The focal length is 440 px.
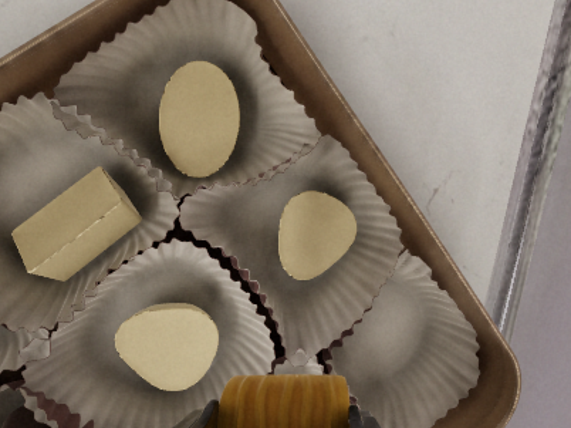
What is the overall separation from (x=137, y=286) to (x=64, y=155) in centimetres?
5.5

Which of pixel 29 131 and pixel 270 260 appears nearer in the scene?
pixel 29 131

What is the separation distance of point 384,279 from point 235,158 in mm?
76

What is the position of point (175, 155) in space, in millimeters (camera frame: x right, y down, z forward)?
(-38, -20, 158)

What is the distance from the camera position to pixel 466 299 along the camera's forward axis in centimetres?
16.1

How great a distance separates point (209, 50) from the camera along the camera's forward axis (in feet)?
0.56

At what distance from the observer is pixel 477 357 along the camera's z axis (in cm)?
17.4

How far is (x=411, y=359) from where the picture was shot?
8.06 inches

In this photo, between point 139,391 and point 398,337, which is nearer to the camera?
point 139,391

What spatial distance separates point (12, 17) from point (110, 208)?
78mm

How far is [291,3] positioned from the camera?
178mm

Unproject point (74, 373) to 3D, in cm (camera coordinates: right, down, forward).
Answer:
(-7.6, 5.8, 17.0)

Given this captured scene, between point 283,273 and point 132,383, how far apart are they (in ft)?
0.24

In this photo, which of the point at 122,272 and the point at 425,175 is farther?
the point at 425,175

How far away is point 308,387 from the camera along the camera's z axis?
108mm

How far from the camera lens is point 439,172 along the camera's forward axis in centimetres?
20.0

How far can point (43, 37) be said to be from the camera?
11.0 cm

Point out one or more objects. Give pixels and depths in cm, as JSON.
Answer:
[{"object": "caramel chocolate", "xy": [286, 425], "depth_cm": 10.1}, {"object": "white oblong chocolate", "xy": [77, 225], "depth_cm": 15.1}]
